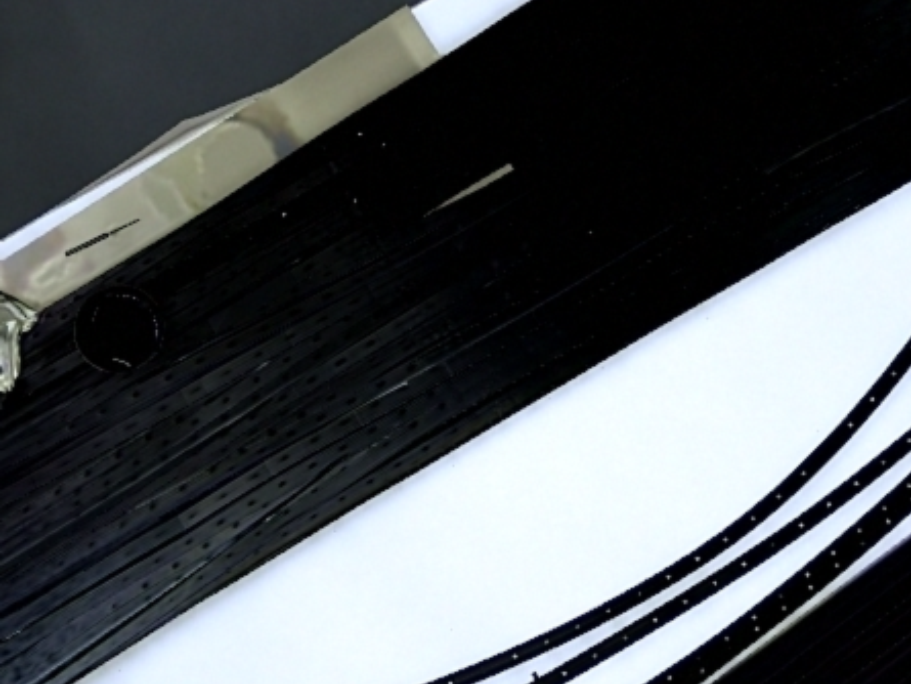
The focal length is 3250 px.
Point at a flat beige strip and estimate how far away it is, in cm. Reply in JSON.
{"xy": [304, 105], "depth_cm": 244.0}
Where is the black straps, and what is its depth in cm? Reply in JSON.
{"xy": [471, 277], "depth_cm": 240.1}
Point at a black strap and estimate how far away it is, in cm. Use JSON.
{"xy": [674, 670], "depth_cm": 234.0}
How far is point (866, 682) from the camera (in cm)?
233.2
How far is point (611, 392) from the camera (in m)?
2.391
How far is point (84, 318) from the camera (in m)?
2.368
